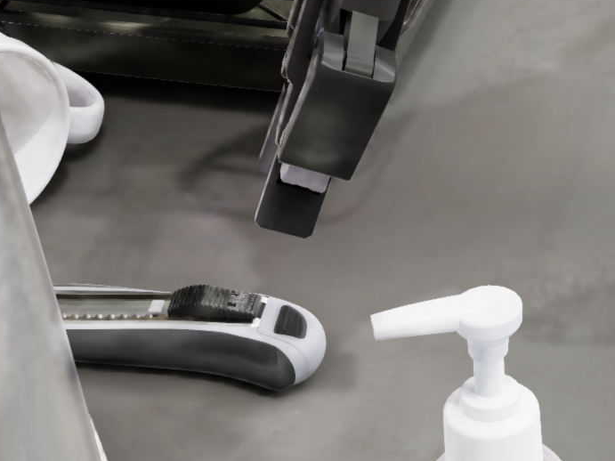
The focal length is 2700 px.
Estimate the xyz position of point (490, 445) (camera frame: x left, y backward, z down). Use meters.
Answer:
(-0.050, -0.735, 0.058)

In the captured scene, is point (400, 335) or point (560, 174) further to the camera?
point (560, 174)

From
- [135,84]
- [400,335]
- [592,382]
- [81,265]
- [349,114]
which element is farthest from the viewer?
[135,84]

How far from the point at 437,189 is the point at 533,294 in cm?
8.5

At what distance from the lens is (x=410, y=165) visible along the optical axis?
45.48 inches

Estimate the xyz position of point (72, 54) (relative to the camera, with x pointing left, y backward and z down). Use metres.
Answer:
(0.105, -1.210, -0.079)

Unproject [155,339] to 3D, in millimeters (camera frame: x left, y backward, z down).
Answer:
(59, -1043, 42)

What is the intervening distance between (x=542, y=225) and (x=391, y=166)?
0.079m

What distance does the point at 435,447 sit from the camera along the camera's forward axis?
1.003 m

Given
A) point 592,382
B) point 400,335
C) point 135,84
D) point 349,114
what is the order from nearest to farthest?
point 400,335
point 349,114
point 592,382
point 135,84

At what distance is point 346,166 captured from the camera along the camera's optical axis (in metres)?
0.935

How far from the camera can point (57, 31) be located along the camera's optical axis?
1201mm

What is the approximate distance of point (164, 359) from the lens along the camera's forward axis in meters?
1.044

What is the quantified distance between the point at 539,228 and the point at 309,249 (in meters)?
0.095

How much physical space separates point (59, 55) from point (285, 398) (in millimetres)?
251

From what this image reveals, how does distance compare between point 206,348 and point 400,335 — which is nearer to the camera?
point 400,335

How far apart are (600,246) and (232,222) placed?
0.154 m

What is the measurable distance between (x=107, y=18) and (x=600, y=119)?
23.8cm

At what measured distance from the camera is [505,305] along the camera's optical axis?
723 mm

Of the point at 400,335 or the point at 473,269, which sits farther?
the point at 473,269

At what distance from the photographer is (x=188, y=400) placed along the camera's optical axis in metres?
1.038

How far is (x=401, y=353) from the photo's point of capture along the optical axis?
1050mm

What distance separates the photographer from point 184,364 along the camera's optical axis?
1043 mm
